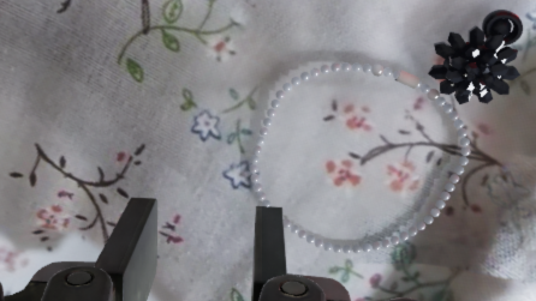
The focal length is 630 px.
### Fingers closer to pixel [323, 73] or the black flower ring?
pixel [323, 73]

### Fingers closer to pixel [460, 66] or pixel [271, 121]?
pixel [271, 121]

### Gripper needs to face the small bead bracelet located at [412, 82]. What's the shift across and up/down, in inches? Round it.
right by 2 inches, up by 1 inch

